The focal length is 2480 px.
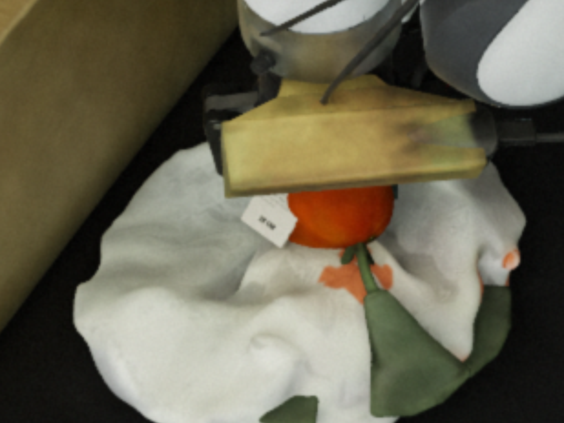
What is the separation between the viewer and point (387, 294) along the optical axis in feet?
4.757

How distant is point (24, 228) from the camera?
4.829 feet

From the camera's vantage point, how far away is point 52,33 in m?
1.373

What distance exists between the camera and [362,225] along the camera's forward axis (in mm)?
1457

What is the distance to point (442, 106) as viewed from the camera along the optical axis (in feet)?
4.268

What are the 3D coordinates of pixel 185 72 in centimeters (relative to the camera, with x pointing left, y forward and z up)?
(6.2, 159.6, 8.9)

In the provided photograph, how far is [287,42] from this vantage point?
1.290 metres

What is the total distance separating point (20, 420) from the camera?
1498 mm

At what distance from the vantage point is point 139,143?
158.5 centimetres

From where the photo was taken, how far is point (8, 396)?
1.506 m
